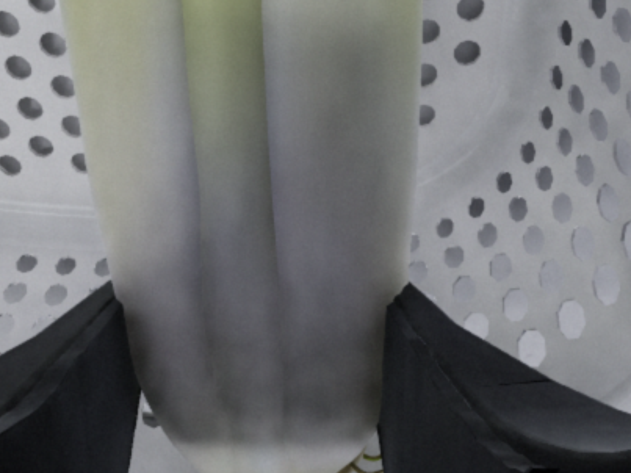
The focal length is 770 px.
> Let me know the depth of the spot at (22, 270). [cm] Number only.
24.9
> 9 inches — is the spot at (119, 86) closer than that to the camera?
yes
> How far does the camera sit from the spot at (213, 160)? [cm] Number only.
10.7
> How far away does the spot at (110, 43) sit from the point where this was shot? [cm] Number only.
10.1
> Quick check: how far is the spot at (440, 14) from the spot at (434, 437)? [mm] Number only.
128
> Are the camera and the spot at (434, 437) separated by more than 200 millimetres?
no
